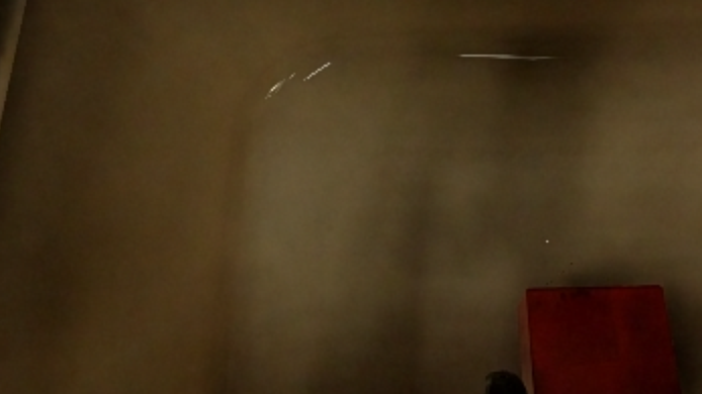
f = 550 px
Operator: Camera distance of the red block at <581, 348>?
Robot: 172 millimetres
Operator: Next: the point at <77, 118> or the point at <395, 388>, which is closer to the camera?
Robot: The point at <77, 118>
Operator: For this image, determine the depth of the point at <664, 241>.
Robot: 222 millimetres
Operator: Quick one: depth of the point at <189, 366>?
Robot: 225 millimetres
